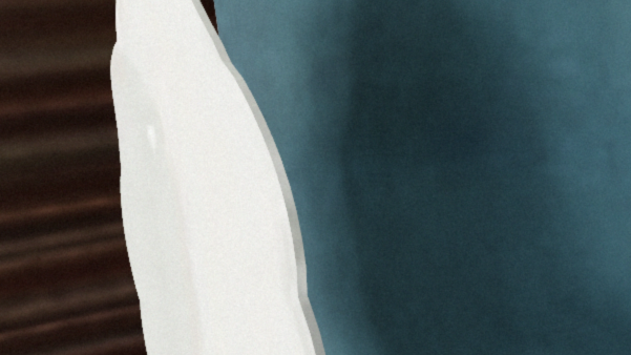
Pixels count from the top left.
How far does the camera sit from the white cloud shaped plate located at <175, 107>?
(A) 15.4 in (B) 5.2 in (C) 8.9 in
(C)
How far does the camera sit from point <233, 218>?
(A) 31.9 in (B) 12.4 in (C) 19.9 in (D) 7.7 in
(D)
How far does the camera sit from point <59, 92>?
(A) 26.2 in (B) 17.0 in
(B)
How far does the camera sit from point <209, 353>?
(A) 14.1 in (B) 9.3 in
(B)
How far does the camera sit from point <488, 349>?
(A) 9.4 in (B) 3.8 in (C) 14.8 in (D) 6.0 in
(A)
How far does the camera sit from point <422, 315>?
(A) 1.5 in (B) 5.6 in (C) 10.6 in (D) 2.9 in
(C)
